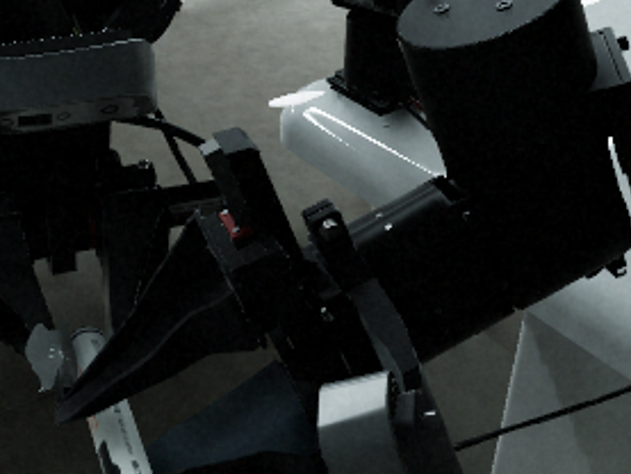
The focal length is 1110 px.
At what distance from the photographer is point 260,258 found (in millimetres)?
351

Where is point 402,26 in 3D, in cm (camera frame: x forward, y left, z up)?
(36.8, -2.9, 7.0)

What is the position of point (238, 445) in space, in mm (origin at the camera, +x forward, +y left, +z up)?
(403, 28, -74)

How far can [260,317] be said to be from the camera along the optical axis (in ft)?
1.185

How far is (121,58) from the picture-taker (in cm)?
40.6

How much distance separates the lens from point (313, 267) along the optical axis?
38.2 centimetres

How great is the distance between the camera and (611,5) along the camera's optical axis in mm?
1040

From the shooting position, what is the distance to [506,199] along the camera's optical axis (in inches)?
14.73

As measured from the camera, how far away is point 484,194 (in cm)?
37.8

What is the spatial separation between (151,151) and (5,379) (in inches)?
27.58

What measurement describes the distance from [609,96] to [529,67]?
0.032 m

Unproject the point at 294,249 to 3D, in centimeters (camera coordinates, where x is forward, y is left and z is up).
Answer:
(38.1, 0.7, -0.4)

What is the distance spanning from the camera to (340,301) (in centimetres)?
36.3

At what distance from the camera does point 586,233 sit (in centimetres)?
38.4

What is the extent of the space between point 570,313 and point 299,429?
12.91 inches

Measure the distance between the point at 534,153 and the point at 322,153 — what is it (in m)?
0.469
